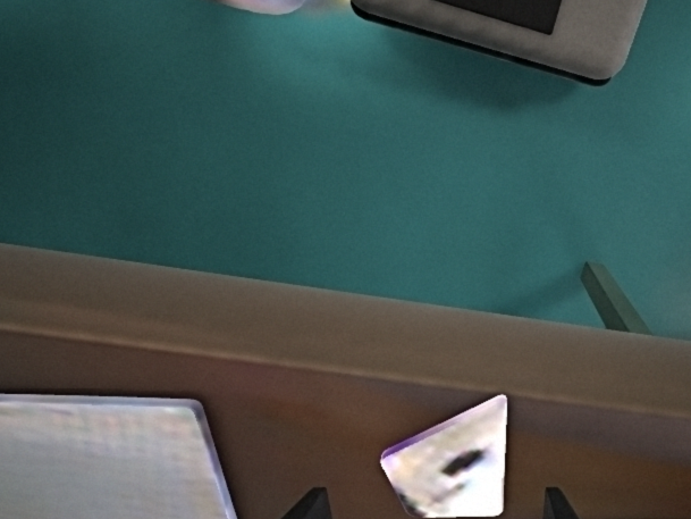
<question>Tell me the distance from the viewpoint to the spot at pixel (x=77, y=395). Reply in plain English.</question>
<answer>Roughly 5.5 in.</answer>
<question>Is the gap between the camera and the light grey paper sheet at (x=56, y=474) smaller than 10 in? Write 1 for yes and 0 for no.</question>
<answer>1</answer>
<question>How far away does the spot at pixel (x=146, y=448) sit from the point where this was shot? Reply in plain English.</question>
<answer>Around 5.4 in.</answer>
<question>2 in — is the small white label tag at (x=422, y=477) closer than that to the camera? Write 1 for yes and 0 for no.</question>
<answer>0</answer>
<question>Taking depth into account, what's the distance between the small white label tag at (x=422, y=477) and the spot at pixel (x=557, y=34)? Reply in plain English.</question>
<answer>They're about 27.8 in apart.</answer>
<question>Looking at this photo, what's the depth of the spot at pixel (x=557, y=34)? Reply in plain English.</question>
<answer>Looks like 22.8 in.</answer>
